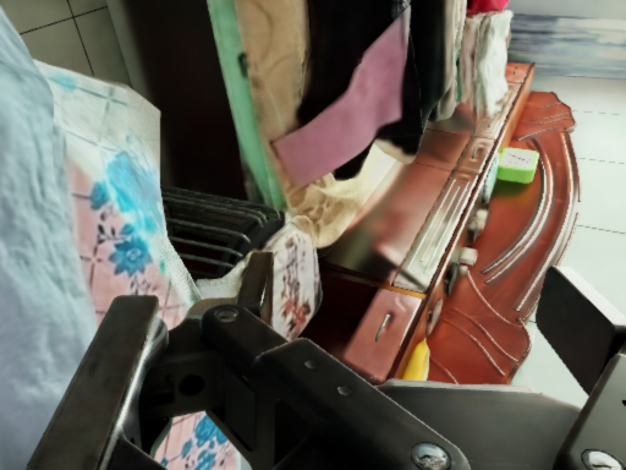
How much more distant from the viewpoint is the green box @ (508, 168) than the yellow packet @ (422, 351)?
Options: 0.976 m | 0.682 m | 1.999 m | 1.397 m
0.682 m

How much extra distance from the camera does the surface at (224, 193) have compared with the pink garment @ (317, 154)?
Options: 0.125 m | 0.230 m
0.230 m

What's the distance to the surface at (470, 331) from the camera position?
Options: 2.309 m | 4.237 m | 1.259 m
1.259 m

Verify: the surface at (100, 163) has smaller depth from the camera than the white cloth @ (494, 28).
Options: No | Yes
Yes

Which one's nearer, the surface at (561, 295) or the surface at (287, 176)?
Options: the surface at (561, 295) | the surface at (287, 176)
the surface at (561, 295)

